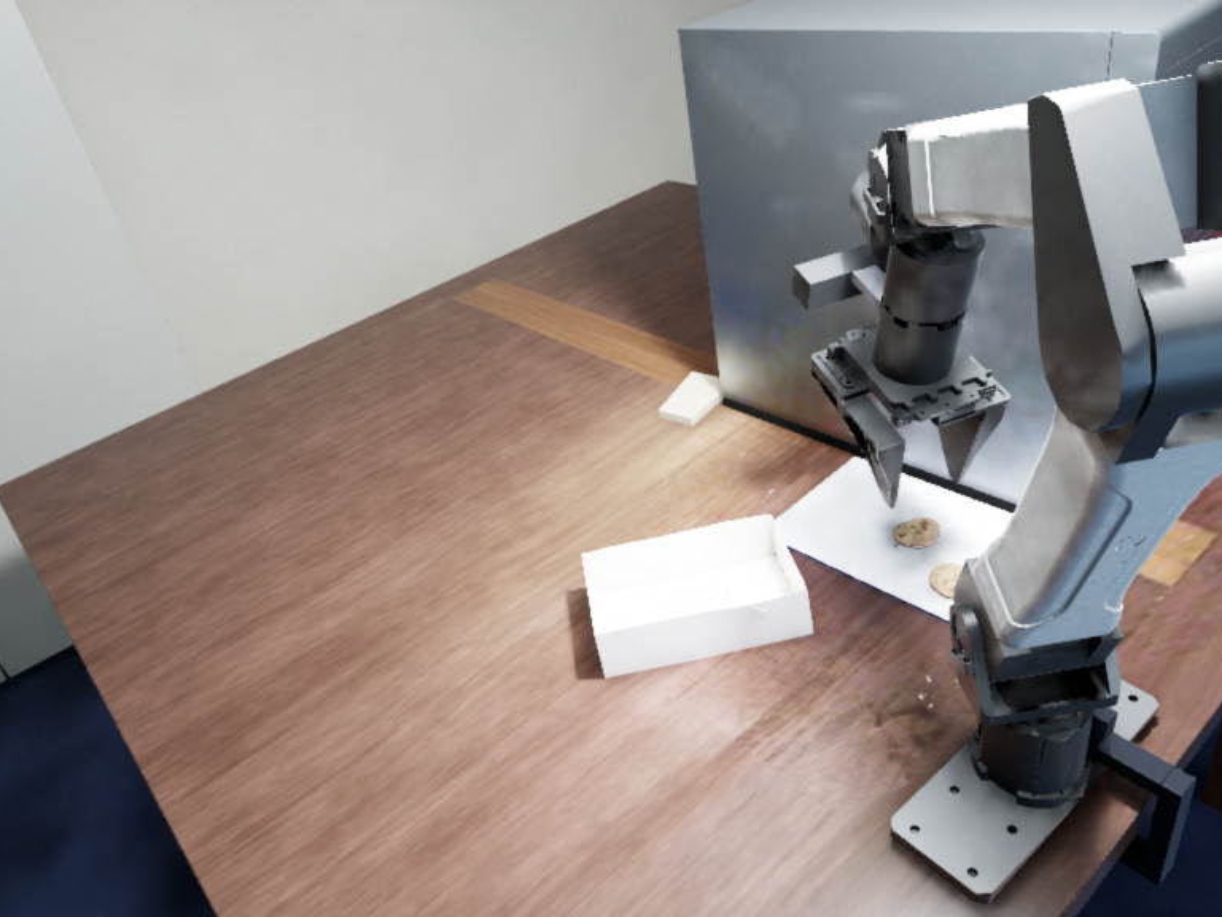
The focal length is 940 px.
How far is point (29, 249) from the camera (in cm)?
174.2
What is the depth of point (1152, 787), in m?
0.561
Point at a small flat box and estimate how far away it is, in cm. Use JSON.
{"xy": [694, 408], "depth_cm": 104.1}
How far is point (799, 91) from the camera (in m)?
0.778
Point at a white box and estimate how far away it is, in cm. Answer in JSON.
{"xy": [630, 624], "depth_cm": 78.8}
